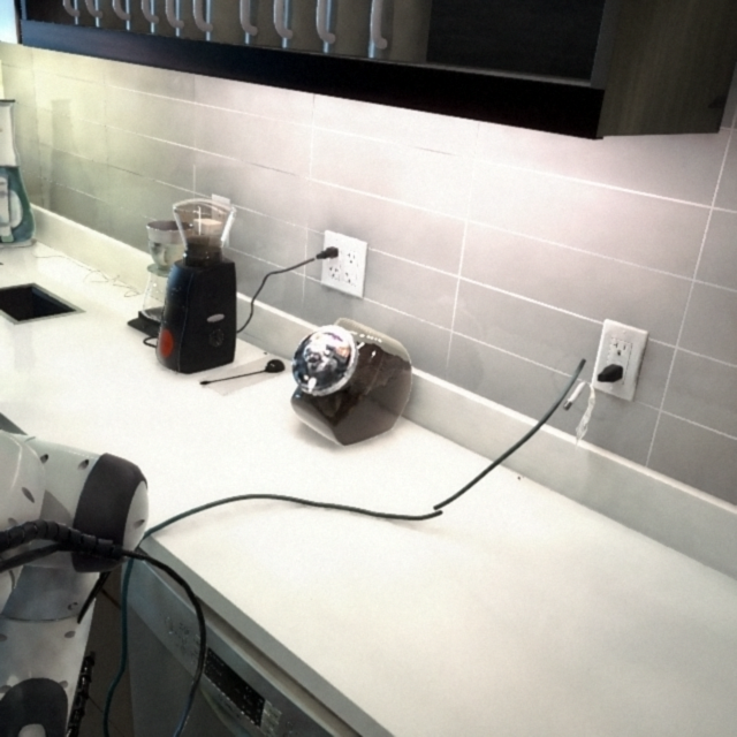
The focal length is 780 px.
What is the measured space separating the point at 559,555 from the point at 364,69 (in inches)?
29.21

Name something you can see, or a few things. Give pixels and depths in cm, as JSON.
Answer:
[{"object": "jar", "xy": [331, 370], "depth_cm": 136.1}, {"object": "cord", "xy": [411, 517], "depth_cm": 119.8}, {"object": "black coffee grinder", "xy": [207, 326], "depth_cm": 163.4}]

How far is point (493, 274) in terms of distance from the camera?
1.347 meters

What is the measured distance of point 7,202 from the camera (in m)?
2.325

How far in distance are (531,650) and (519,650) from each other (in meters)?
0.015

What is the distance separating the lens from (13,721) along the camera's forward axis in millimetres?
703

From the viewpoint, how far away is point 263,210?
1.729 metres

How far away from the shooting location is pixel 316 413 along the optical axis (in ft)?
4.570

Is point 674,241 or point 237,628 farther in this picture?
point 674,241

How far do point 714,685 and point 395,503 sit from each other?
51.6cm

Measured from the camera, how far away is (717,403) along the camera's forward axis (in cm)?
112.9

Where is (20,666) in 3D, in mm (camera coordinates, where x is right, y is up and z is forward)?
(-323, -276, 724)

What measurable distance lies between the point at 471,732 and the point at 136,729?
723mm

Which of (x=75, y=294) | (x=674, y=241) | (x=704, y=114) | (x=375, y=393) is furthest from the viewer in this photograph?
(x=75, y=294)

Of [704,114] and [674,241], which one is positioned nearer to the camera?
[704,114]

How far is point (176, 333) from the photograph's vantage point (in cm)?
161.7

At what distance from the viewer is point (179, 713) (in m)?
1.155

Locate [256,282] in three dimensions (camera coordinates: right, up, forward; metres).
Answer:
(-0.259, 0.198, 1.804)
